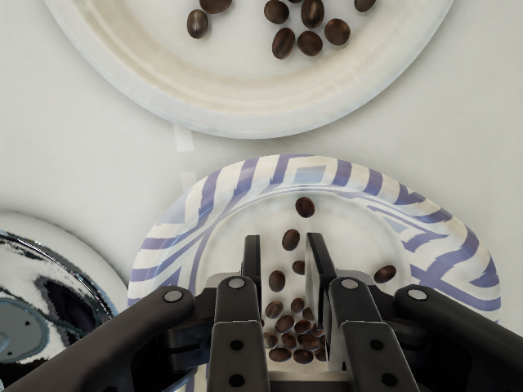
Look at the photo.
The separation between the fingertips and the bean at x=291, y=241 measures 10 mm.
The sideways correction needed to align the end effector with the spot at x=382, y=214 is 43 mm right.
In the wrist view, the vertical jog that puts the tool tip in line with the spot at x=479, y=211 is 14 mm up.
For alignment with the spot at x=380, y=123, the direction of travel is right.
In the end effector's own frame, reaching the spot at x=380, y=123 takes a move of 42 mm right, 55 mm up and 15 mm forward.
